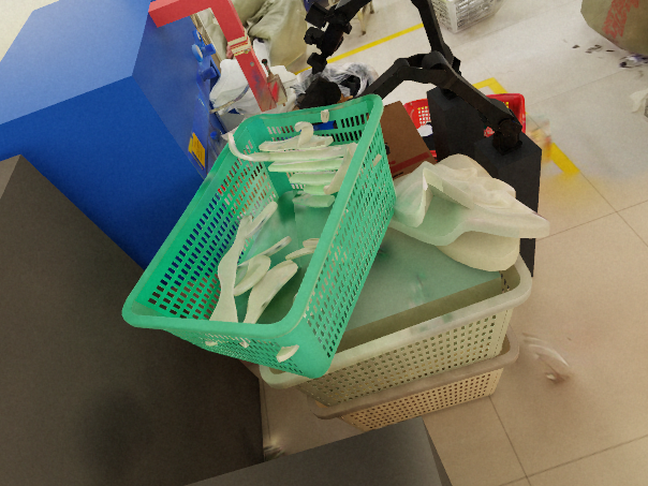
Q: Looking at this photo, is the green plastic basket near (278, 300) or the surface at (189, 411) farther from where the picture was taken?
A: the surface at (189, 411)
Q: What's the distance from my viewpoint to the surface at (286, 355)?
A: 79cm
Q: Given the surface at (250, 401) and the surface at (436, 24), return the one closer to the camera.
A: the surface at (436, 24)
